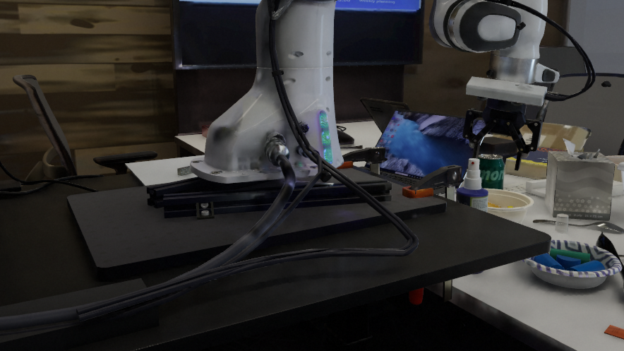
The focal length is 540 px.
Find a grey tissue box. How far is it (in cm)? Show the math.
Position in the image: (591, 188)
Edge pixels: (546, 183), (612, 187)
Apparent span = √((612 − 546)² + (187 − 183)²) = 66 px
Real span ≈ 14.3 cm
Depth = focal length × real span ÷ apparent span = 540 × 14.3 ÷ 66 = 117.0 cm
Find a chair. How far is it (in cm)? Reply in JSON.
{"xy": [59, 143], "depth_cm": 158.6}
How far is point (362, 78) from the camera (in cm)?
271.0
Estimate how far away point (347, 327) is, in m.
0.873
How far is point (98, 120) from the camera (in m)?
2.494
